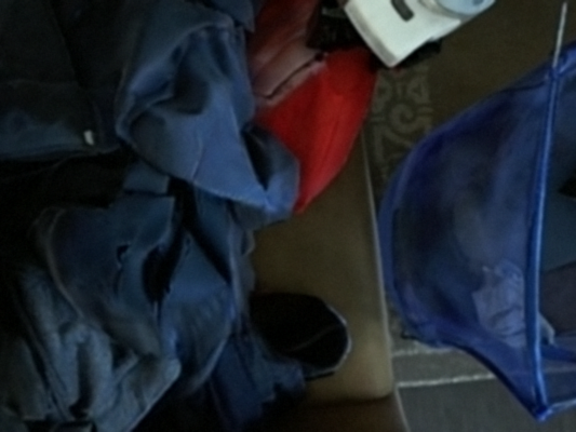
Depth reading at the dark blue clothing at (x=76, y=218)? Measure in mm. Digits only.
402
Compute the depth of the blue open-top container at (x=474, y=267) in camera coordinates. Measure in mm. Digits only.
539
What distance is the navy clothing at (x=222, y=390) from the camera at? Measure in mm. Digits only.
536
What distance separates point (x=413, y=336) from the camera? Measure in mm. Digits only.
956
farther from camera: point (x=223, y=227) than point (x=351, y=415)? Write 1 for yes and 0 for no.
0
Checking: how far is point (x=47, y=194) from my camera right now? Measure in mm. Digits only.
445
